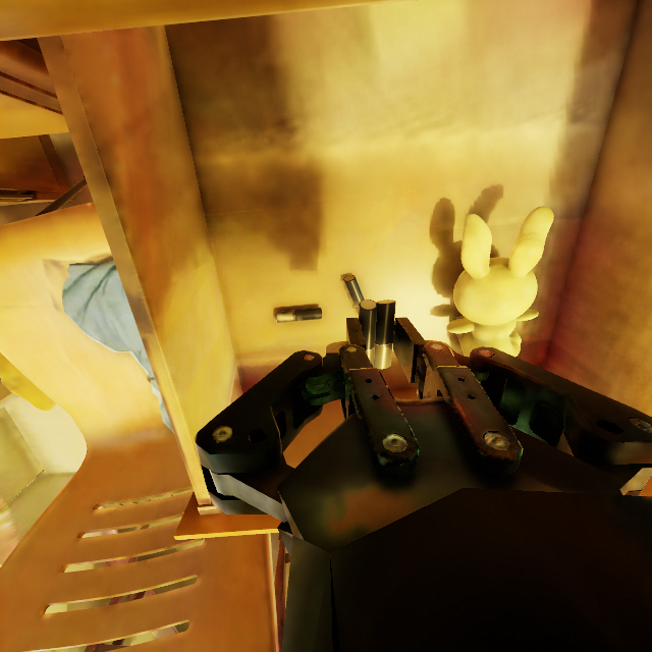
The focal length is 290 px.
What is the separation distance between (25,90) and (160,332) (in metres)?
0.121

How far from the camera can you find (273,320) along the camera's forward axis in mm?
269

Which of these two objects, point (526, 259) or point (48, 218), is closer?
point (526, 259)

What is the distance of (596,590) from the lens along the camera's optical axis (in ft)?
0.091

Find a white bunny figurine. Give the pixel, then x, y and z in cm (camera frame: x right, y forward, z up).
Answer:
[503, 282], at (13.3, 21.6, 3.2)

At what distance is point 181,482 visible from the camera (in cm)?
47.7

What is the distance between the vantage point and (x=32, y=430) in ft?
2.999

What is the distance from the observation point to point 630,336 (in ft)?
0.703

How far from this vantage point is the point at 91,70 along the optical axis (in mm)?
117

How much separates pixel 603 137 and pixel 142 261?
0.333 metres

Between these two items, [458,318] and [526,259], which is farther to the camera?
[458,318]

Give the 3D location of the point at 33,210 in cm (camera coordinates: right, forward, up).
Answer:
(-80.0, 78.8, 31.6)

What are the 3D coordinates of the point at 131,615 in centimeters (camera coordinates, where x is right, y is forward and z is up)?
(-23.7, 35.2, -35.4)

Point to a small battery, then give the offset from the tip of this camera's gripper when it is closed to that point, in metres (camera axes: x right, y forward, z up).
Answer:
(381, 352), offset (0.004, 0.000, -0.012)

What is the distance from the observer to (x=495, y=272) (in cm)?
21.8

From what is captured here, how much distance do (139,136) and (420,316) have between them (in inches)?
9.45

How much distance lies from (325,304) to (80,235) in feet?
1.310

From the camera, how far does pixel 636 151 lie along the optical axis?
0.201 meters

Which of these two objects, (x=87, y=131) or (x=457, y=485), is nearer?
(x=457, y=485)
